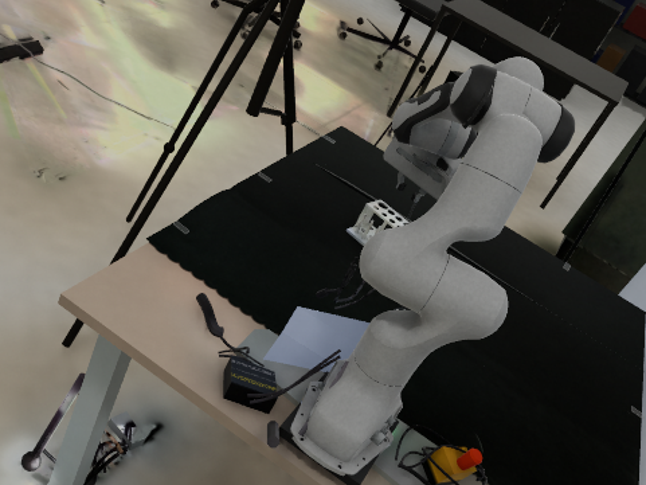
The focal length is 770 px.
(1) Could you check which is nearer to the camera, the white test tube rack near (367, 229) or the emergency stop box near (459, 464)?
Solution: emergency stop box
(2) Can you measure point (430, 462) to the emergency stop box near (459, 464) in metres? Leave out the unit.
Solution: 0.06
(3) distance from camera to point (560, 292) in metres? Leave out the unit.
Solution: 2.29
